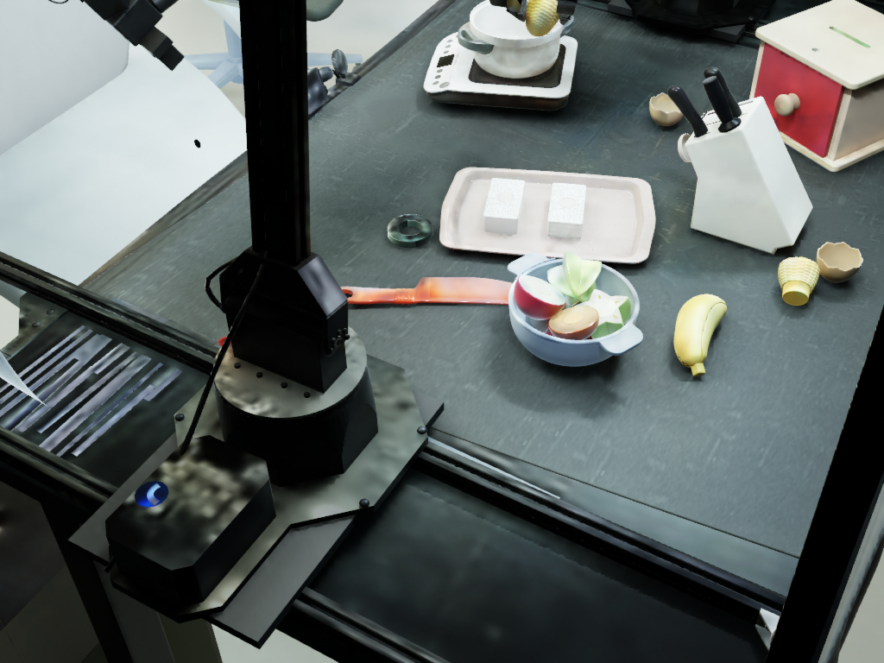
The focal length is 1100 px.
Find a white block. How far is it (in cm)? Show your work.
Location: (505, 204)
Opposite edges: (486, 202), (522, 209)
Span in pixels = √((522 − 486)² + (209 − 202)²) = 37 px
Real span ≈ 4.1 cm
Distance = focal length × real span / span in pixels = 1100 × 4.1 / 37 = 121.9 cm
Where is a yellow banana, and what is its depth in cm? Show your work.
Location: (699, 321)
Opposite edges: (675, 326), (711, 338)
Span in pixels = √((711 − 675)² + (338 − 326)²) = 38 px
Real span ≈ 3.4 cm
Distance = focal length × real span / span in pixels = 1100 × 3.4 / 38 = 98.4 cm
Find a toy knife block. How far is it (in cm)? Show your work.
Location: (775, 198)
Opposite edges: (705, 114), (768, 253)
Span in pixels = √((768 − 705)² + (253 − 114)²) = 153 px
Real span ≈ 15.7 cm
Distance = focal length × real span / span in pixels = 1100 × 15.7 / 153 = 112.9 cm
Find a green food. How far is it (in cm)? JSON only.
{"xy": [579, 279], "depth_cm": 102.0}
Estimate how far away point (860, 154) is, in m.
1.249
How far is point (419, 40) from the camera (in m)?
1.483
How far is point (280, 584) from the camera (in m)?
0.821
